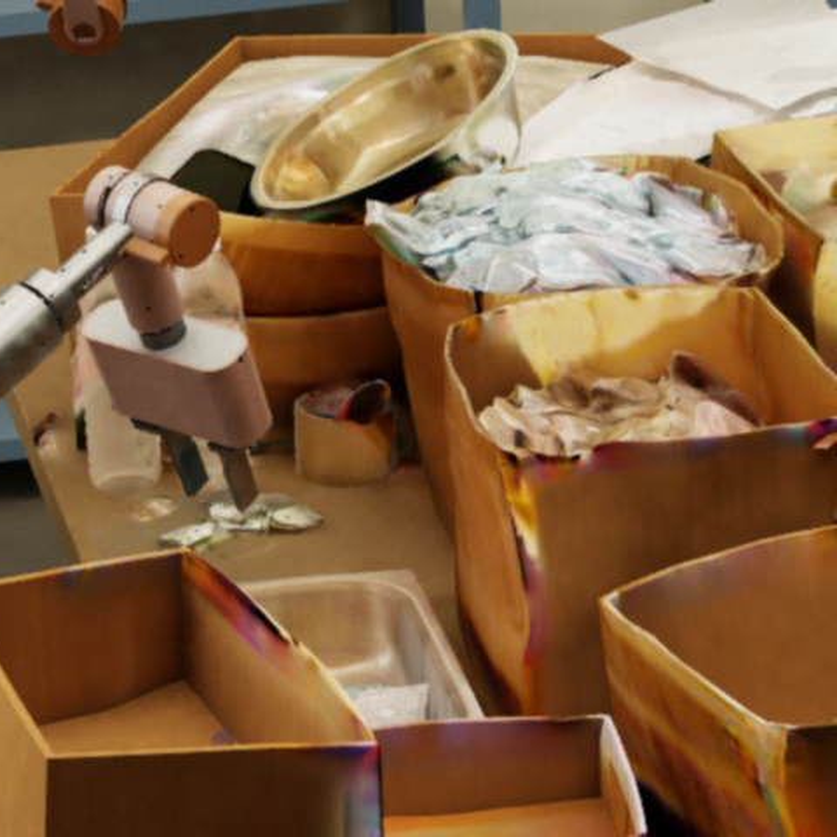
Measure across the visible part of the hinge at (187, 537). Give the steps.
Physical size ≈ 4.5 cm
Edges: (156, 537), (212, 537)
Apparent size = 212 - 156 = 56 px
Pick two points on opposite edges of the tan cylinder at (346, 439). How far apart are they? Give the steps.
Physical size ≈ 8.4 cm
Edges: (295, 439), (395, 439)
Apparent size = 395 - 295 = 100 px
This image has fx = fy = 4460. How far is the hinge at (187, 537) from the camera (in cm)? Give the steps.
Depth = focal length * physical size / apparent size = 4460 * 4.5 / 56 = 358.4 cm
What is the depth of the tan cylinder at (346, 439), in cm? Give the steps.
Depth = focal length * physical size / apparent size = 4460 * 8.4 / 100 = 374.6 cm
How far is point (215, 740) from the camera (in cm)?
276.1
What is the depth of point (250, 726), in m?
2.738
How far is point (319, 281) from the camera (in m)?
3.735
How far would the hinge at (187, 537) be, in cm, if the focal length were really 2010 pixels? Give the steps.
Depth = focal length * physical size / apparent size = 2010 * 4.5 / 56 = 161.5 cm
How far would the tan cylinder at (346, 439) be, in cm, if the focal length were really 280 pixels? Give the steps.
Depth = focal length * physical size / apparent size = 280 * 8.4 / 100 = 23.5 cm
